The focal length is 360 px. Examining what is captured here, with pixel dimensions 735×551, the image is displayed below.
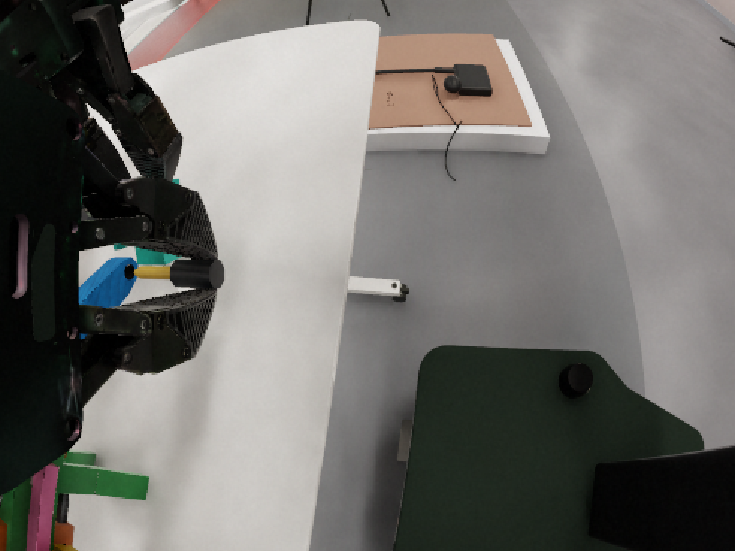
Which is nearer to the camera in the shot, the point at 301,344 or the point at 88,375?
the point at 88,375

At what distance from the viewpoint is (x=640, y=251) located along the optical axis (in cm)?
106.1

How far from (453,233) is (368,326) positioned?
42.1cm

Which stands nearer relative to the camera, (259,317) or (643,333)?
(259,317)

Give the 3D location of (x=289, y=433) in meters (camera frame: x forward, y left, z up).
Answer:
(0.200, 0.046, -0.095)

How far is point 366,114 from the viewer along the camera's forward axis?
0.332 meters

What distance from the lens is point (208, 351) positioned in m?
0.231

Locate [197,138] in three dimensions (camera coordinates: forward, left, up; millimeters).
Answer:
(353, 185, 155)

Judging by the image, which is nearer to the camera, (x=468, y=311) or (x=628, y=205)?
(x=468, y=311)

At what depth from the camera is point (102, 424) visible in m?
0.208

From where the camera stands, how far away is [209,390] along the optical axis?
0.217 metres

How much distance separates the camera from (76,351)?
6.2 centimetres

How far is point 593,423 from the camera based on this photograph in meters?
0.572

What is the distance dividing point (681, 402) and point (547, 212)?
0.805 m

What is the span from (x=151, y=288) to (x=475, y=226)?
42.70 inches

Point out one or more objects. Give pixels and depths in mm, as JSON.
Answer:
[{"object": "pin", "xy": [191, 276], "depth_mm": 179}, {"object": "white box", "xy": [489, 139], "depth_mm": 1288}]

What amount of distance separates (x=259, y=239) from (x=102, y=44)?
0.597 feet

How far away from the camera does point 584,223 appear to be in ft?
3.743
